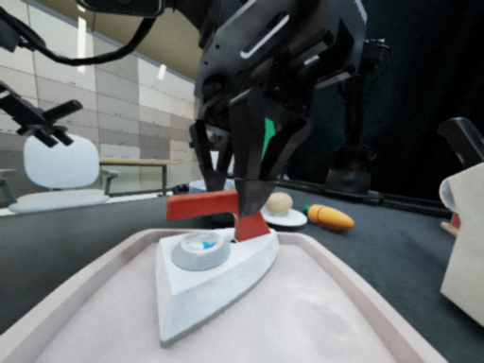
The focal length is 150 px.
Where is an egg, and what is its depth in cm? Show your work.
Pixel: (275, 207)
Edge pixels: (278, 192), (278, 214)
Apparent size = 214 - 192 = 22 px
True size ≈ 4.1 cm
Depth = focal length × true size / apparent size = 150 × 4.1 / 22 = 28.0 cm
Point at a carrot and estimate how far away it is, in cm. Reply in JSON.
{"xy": [346, 223], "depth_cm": 22.4}
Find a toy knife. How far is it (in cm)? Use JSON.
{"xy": [467, 150], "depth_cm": 12.2}
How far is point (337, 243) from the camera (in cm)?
20.5
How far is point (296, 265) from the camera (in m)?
0.151
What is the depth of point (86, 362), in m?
0.071
